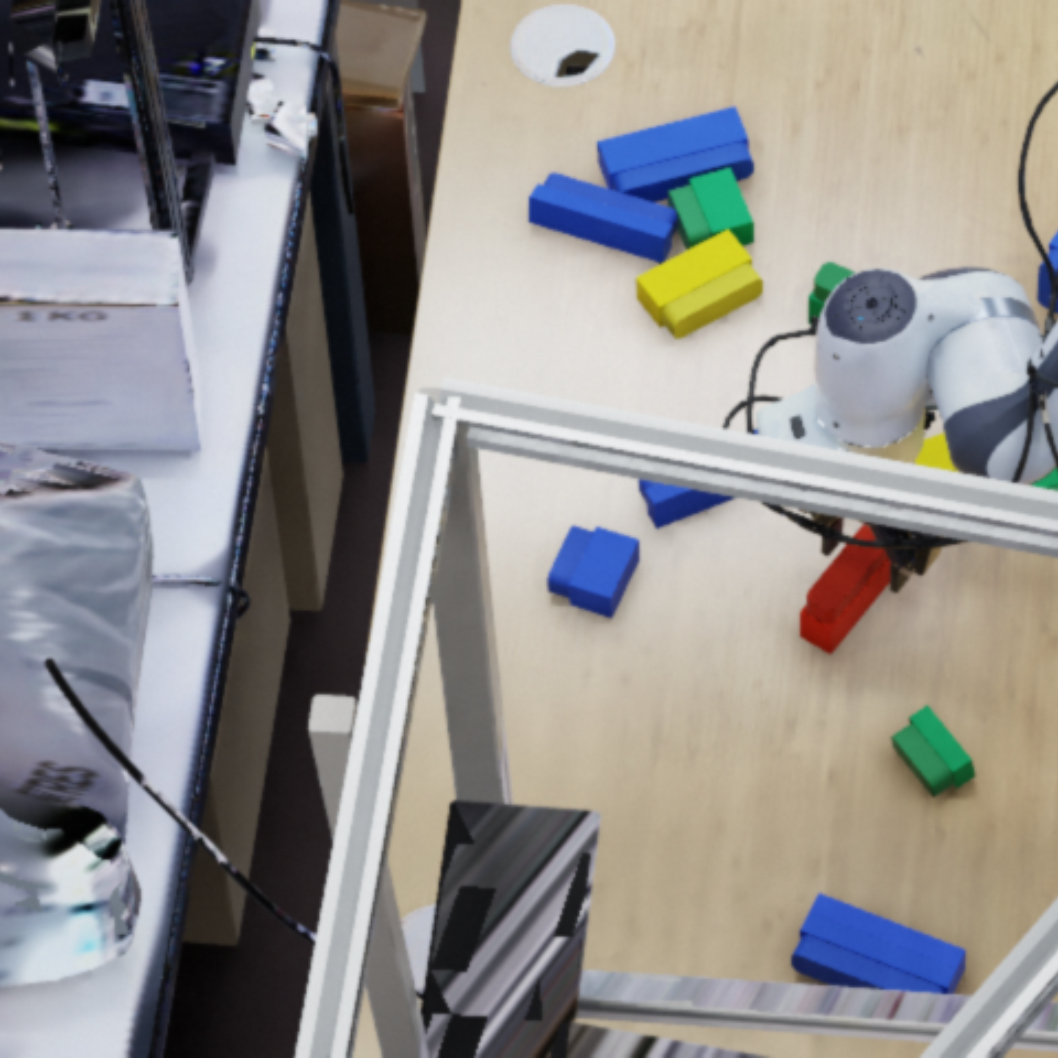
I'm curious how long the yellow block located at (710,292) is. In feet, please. 0.3 feet
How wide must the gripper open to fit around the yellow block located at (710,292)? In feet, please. 0.2 feet
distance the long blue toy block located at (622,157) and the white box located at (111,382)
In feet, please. 1.8 feet
